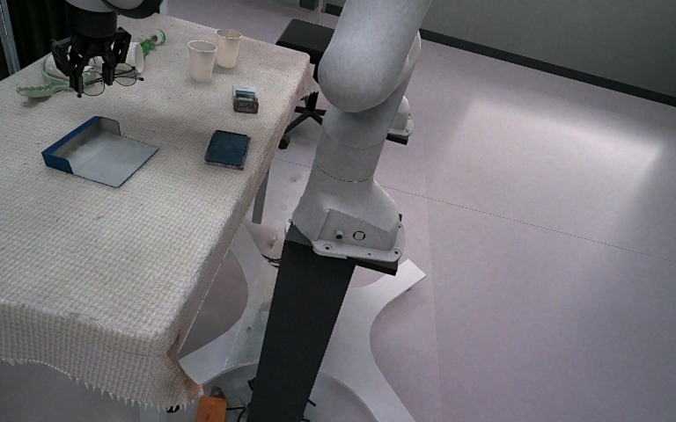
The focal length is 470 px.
- Using depth, how far is the date stamp seen at x=240, y=96 from the dark blue square box seen at x=220, y=148?
- 24.9 centimetres
- Estimate how far from the lens the spot at x=292, y=406 is.
- 120.1 centimetres
- Camera-wise, the dark blue square box seen at x=220, y=148 or the spot at x=334, y=225, which is closer?
- The spot at x=334, y=225
- So how far is the spot at x=357, y=201 from the spot at x=304, y=305?
- 27.8 centimetres
- What depth does the camera see the eyeglasses seen at x=92, y=78 at?
- 86.8 centimetres
